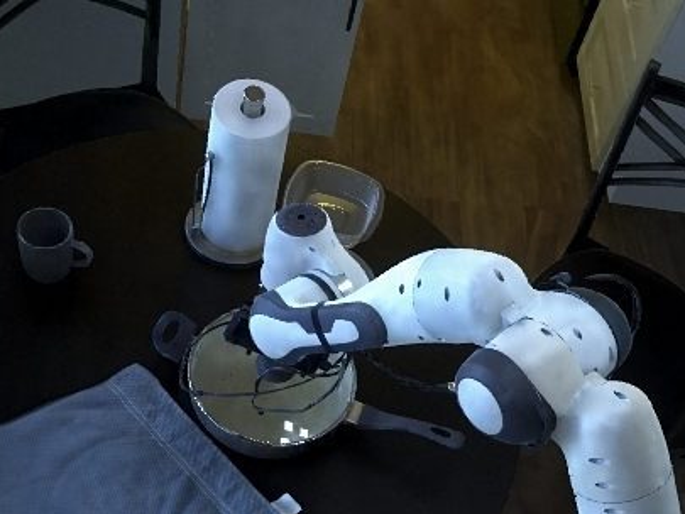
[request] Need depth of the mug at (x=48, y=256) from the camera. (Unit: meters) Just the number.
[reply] 1.92
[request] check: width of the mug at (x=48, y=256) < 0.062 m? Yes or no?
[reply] no
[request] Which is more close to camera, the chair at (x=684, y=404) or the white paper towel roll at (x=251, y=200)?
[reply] white paper towel roll
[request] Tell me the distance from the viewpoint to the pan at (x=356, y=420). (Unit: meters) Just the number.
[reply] 1.90
